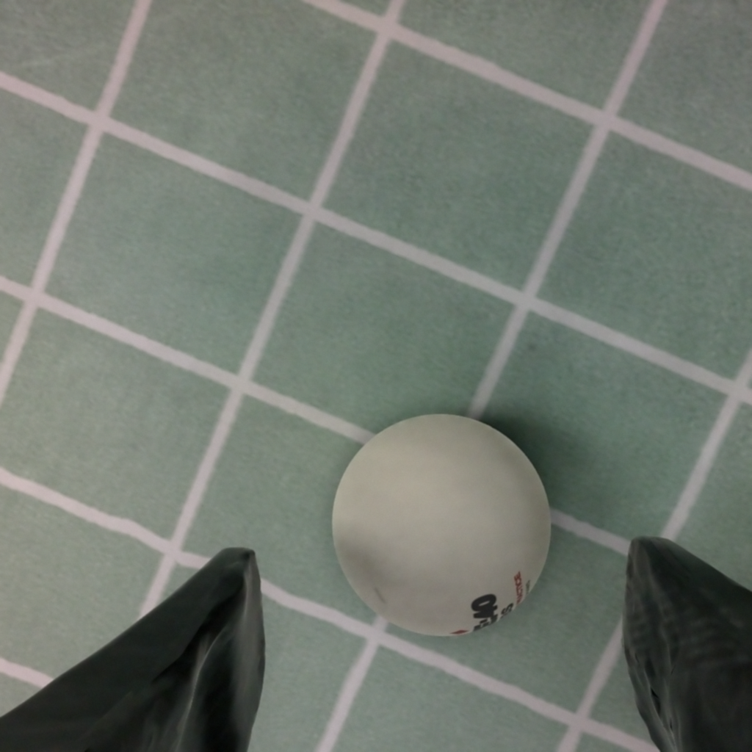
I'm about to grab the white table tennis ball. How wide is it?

38 mm

